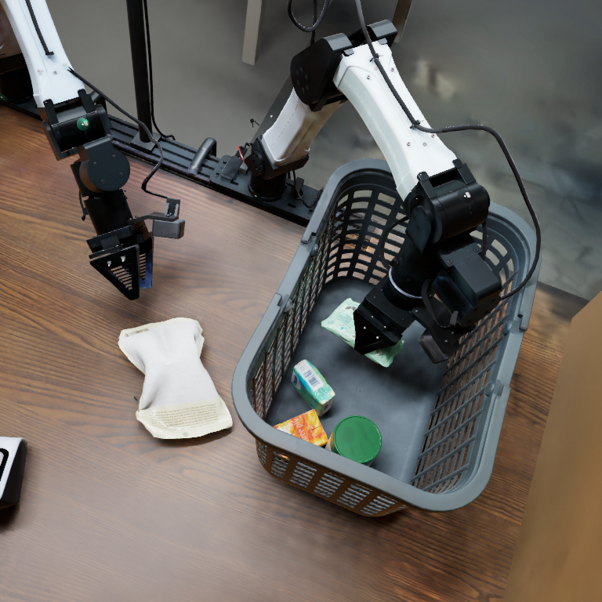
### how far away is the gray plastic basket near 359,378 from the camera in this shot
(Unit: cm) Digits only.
105.0

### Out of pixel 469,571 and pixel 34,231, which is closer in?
pixel 469,571

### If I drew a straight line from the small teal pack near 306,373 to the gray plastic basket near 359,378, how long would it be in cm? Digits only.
10.5

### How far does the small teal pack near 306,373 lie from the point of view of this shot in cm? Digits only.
98.7

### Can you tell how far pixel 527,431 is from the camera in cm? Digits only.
107.2

